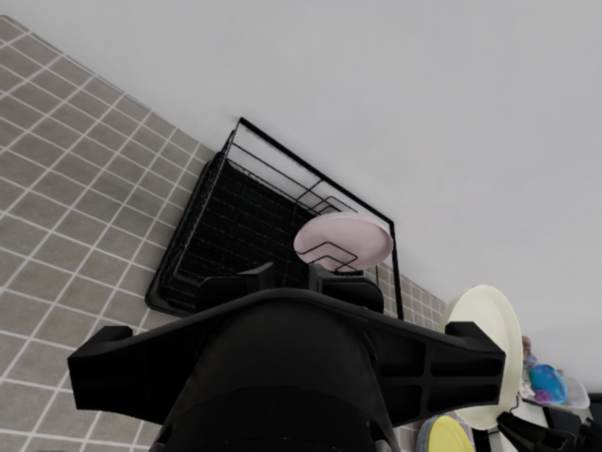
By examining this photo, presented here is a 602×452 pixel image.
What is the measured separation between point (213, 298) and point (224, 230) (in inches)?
15.40

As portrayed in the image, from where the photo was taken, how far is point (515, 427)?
355 millimetres

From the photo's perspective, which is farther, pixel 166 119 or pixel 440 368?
pixel 166 119

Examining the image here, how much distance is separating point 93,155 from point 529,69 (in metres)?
0.62

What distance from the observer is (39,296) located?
0.32 meters

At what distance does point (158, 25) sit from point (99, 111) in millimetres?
166

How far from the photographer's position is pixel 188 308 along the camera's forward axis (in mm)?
397

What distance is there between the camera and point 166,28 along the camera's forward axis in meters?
0.40

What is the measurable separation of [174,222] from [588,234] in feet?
2.67

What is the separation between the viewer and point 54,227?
351 millimetres

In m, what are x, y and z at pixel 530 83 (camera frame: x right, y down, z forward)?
(0.316, -0.196, 0.383)

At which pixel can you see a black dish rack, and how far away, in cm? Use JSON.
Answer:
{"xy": [268, 138], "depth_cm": 49.2}

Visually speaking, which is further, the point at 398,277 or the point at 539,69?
the point at 398,277

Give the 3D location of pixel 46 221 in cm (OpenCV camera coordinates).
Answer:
(-31.9, -0.5, 34.9)

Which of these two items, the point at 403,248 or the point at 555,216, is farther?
the point at 403,248

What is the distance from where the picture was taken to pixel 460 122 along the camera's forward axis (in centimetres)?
44.2

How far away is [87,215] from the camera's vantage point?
0.38m

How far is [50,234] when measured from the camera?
1.135 ft
